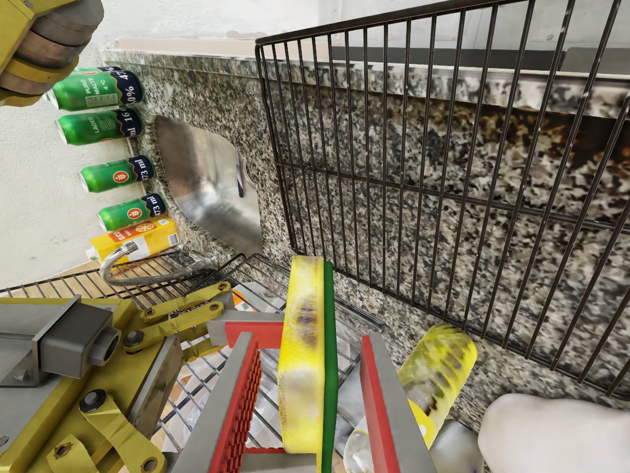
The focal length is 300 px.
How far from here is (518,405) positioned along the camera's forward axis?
0.304 meters

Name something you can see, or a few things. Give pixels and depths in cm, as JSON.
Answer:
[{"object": "black wire rack", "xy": [454, 4], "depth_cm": 19.6}, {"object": "chrome faucet", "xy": [110, 280], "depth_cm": 58.1}, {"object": "yellow scrub sponge", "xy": [314, 415], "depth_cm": 10.7}, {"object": "green can", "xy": [101, 84], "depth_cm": 60.6}]

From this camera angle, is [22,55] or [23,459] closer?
[23,459]

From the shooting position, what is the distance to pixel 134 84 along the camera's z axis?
0.645 m

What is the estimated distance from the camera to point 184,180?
2.852ft

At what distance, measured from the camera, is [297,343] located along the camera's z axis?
11.2 centimetres

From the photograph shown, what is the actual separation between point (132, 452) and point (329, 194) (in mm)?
310

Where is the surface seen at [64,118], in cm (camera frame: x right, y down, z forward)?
(-52.3, -24.5, 64.4)

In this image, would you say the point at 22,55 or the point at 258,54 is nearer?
the point at 22,55

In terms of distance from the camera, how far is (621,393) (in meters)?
0.253

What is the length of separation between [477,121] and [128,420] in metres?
0.287

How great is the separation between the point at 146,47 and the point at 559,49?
2.853 ft

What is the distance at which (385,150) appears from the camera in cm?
29.9

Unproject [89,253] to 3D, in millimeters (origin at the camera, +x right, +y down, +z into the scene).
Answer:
(-556, 43, 755)

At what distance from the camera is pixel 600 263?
0.217 meters

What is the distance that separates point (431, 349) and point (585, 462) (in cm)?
14.7

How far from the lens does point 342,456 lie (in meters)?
0.431

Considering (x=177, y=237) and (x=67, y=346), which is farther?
(x=177, y=237)
